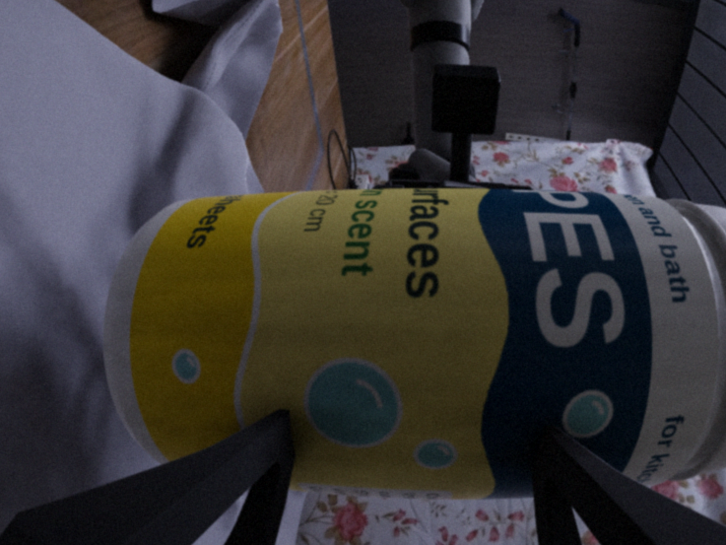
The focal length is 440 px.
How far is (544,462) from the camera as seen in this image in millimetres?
93

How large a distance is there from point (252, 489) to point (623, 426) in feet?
0.310

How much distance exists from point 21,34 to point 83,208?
0.107 m

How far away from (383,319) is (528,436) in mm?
47

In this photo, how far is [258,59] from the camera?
1.327 feet

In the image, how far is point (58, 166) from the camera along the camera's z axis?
0.197 m

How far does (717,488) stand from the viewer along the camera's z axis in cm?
53.9

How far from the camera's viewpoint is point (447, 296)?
104mm

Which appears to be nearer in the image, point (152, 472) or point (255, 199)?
point (152, 472)

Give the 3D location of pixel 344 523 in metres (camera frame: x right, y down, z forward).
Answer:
(-0.039, 0.405, 0.634)

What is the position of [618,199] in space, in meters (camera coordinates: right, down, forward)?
(0.080, -0.024, 0.121)

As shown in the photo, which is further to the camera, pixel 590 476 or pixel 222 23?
pixel 222 23

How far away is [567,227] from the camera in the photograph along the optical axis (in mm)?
110

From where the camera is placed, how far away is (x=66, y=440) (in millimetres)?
192

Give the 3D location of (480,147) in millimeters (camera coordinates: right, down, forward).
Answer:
(341, -373, 1235)

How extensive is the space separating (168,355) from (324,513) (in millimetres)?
650

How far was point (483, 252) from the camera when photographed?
0.108 meters

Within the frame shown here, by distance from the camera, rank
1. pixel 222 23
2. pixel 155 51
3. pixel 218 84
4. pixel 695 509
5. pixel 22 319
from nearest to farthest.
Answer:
pixel 22 319
pixel 155 51
pixel 222 23
pixel 218 84
pixel 695 509

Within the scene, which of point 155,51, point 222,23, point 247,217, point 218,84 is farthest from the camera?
point 218,84

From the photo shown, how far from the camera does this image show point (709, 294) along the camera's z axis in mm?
92

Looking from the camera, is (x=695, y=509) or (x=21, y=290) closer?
(x=21, y=290)

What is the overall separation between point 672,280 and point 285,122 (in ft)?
2.026

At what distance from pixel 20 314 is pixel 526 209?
0.232 meters
